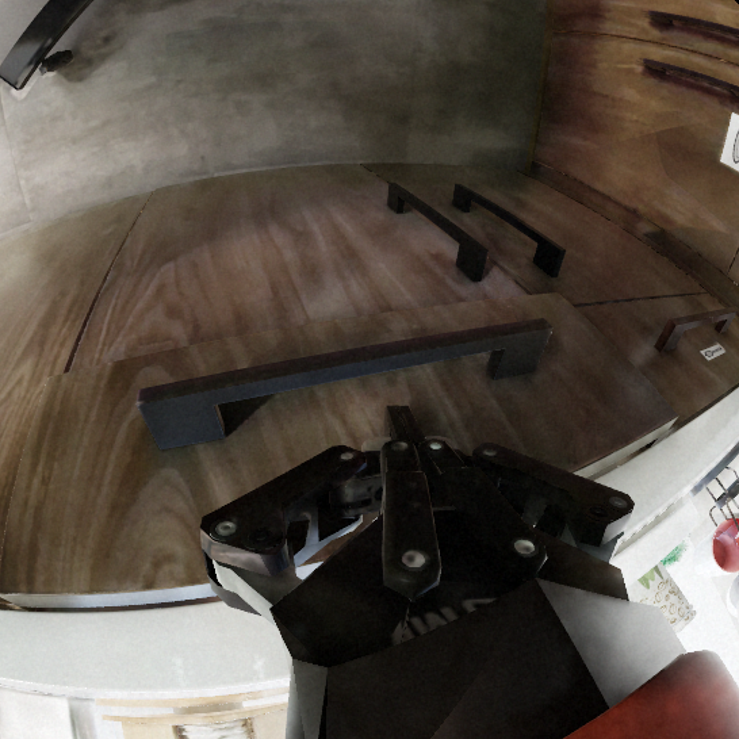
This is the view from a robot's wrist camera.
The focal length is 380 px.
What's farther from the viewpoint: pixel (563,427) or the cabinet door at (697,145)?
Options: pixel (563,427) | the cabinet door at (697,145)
the cabinet door at (697,145)
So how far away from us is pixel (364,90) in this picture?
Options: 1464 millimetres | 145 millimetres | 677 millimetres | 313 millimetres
677 millimetres
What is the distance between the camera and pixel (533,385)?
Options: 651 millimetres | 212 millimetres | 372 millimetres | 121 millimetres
212 millimetres
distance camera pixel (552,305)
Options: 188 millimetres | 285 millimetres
285 millimetres
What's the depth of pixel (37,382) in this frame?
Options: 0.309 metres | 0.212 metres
0.212 metres
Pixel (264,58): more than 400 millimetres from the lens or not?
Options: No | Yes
Yes
